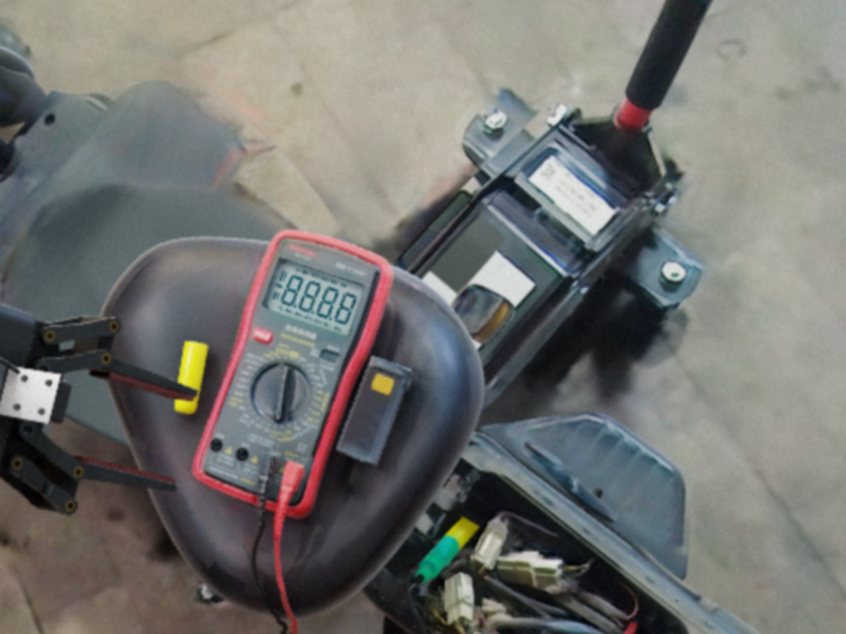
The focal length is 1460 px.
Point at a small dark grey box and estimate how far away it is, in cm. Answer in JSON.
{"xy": [374, 414], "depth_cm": 98.6}
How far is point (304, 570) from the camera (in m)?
0.988
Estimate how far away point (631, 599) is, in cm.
114.9
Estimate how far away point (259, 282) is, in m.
1.028
